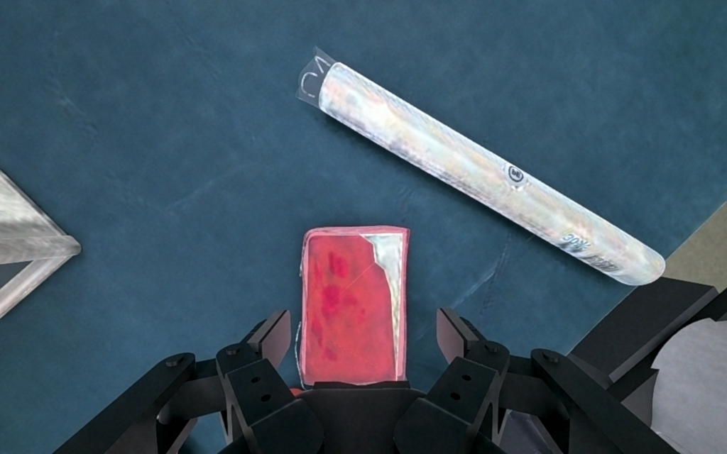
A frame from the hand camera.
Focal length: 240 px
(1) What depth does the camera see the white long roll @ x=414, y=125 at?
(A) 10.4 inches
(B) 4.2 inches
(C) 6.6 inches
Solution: C
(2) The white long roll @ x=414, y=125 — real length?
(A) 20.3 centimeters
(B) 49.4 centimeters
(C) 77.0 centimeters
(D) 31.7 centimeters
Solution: D
